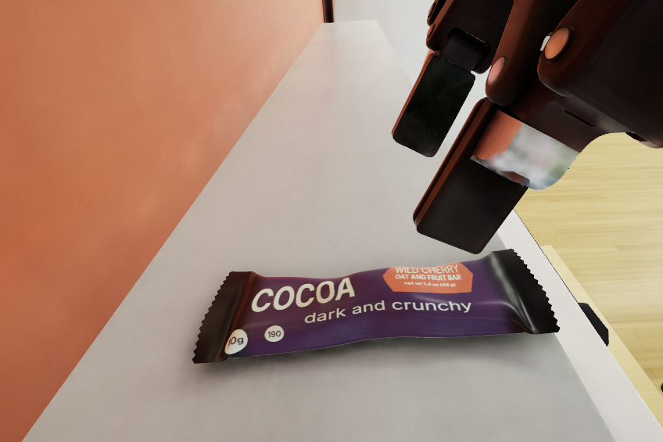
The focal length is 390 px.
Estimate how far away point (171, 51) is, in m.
0.252
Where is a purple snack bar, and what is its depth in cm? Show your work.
Position in the image: (365, 310)
Edges: (204, 318), (542, 289)
Apparent size = sqrt((542 - 204)**2 + (318 - 289)**2) = 339 px
True size ~ 14.4 cm
Depth = focal length * true size / apparent size = 390 * 14.4 / 339 = 16.6 cm
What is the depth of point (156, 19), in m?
0.235
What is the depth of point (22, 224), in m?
0.137
